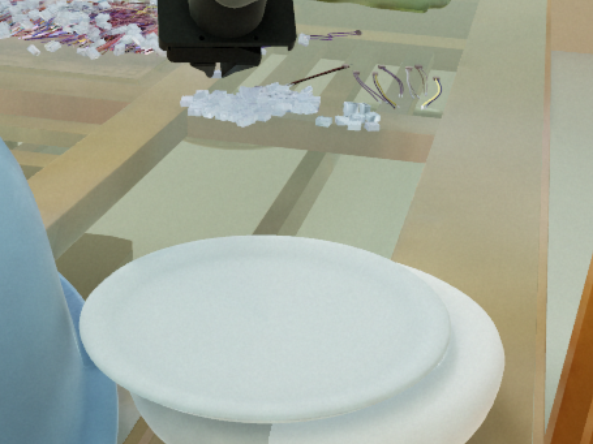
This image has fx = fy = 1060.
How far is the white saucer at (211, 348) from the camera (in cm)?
41.4
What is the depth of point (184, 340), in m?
0.42
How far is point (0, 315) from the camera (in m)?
0.35
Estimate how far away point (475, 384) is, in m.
0.41
